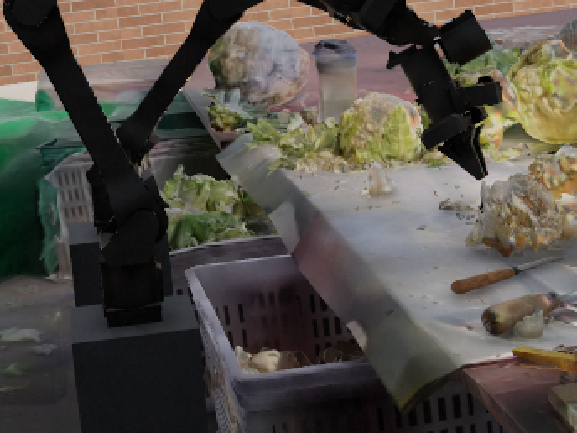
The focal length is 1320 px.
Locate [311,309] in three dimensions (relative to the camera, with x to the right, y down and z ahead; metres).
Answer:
(0.035, 0.144, 2.060)

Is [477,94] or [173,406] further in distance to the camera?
[477,94]

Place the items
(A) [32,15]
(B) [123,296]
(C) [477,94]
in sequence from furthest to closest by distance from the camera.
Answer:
(C) [477,94], (B) [123,296], (A) [32,15]

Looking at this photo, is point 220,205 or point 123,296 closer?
point 123,296

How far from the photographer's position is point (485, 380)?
4.103 feet

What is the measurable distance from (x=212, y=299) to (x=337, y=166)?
15.22 inches

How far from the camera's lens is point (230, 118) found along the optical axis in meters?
2.820

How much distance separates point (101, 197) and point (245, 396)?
1.700 ft

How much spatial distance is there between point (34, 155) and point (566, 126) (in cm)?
142.9

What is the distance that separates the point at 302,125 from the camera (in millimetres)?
2822

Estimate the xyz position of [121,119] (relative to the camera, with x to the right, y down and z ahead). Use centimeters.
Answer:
(-42.9, -24.9, 343.5)

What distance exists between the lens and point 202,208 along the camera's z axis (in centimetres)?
246.4

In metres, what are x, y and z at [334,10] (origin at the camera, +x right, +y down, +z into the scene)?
(0.053, -0.235, 1.509)

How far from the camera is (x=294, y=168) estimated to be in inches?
91.05

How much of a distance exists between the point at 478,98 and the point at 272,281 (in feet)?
1.427

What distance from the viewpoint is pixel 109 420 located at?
1.497m

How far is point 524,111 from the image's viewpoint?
2.341 metres

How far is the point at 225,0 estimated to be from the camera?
73.29 inches

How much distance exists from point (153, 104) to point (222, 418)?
46.2 cm

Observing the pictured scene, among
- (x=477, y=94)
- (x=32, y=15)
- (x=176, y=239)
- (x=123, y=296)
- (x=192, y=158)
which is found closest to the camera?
(x=32, y=15)

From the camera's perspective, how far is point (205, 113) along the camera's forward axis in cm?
315.4

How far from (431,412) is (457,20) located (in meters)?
0.592

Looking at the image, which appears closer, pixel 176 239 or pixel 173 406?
pixel 173 406
